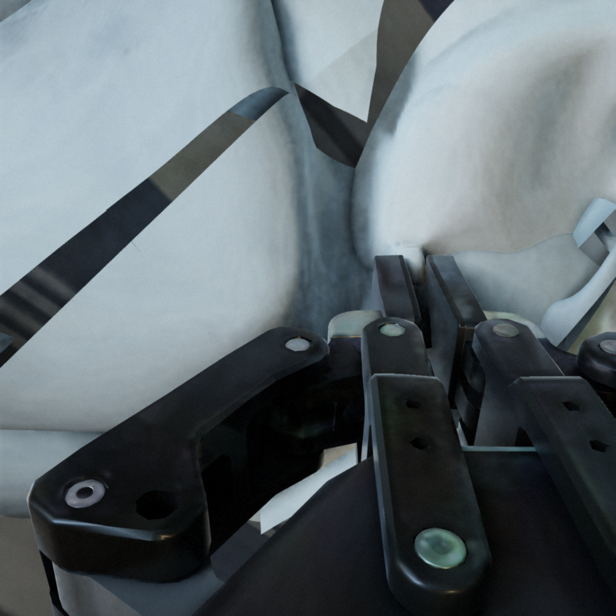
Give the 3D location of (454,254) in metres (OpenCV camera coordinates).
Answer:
(0.039, -0.014, 0.177)

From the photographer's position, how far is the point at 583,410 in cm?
9.8

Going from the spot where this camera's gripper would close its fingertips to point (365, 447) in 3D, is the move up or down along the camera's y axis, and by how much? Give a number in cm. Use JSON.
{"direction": "down", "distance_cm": 2.7}

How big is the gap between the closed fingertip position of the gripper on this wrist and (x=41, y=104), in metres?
0.115

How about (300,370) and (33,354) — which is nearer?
(300,370)

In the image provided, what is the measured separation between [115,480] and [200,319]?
0.073 meters

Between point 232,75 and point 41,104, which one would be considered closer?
point 232,75

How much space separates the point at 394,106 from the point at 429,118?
0.079 feet

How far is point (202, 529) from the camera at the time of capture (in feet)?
0.280

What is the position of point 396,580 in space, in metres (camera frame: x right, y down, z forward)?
(0.010, 0.030, 0.073)

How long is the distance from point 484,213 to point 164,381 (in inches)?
3.61

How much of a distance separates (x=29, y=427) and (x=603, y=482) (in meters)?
0.142

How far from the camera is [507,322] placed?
131 mm

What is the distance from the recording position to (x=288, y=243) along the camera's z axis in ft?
0.521

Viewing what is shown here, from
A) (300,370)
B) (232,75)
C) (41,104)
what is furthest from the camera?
(41,104)

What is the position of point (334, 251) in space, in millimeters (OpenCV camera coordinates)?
(8, -16, 188)

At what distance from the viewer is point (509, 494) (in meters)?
0.092

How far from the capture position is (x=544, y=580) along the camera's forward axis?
79 millimetres

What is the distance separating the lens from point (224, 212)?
6.23 inches

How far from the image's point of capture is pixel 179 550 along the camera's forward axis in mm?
83

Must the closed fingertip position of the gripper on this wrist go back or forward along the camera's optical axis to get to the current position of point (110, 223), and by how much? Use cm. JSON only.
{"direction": "forward", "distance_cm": 10.0}

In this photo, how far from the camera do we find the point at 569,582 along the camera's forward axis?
0.079 m

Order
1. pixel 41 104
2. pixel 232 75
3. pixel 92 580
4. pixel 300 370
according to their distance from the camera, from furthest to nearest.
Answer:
pixel 41 104 > pixel 232 75 > pixel 300 370 > pixel 92 580

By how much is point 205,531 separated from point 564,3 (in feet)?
0.539

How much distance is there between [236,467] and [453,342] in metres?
0.056

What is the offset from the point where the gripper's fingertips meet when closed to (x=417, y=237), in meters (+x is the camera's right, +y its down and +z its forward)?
(0.002, -0.014, 0.000)

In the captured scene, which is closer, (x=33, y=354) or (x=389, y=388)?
(x=389, y=388)
